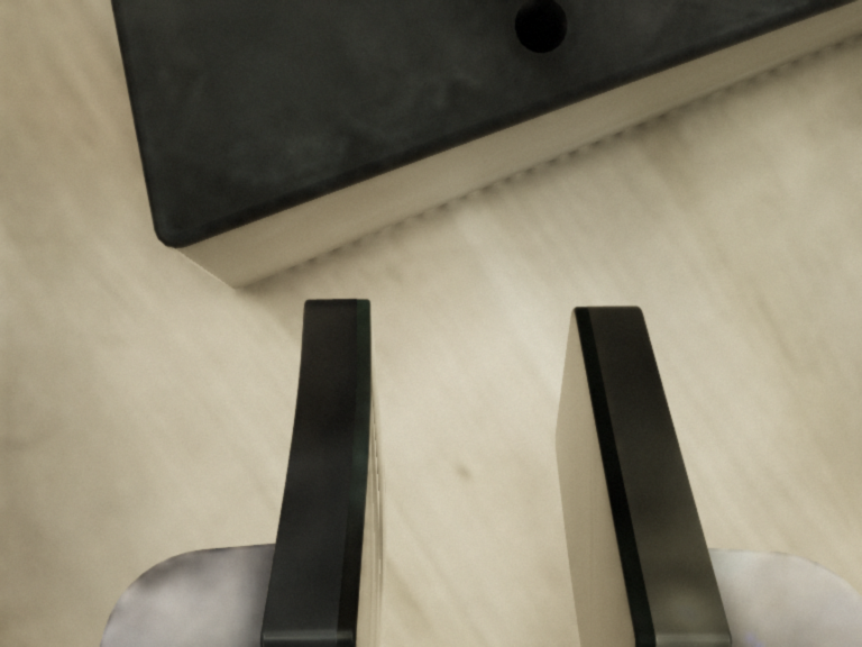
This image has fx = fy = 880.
> What is the current distance between the fingertips and the spot at 507,352 (centimetres)? Answer in a sentence.
The spot at 507,352 is 9.5cm away.
> By how much should the gripper move forward to bring its tips level with the spot at 470,368 (centimetres)? Tell me briefly.
6.9cm in the pointing direction.
> How much more forward travel do the fingers need to be level with the spot at 421,126 (centimetres)? Tell me briefly.
About 5.9cm, forward only.
> How far to the side of the end effector does the spot at 421,126 lie (centimetres)? Tell me briefly.
Roughly 0.6cm left for the spot at 421,126.
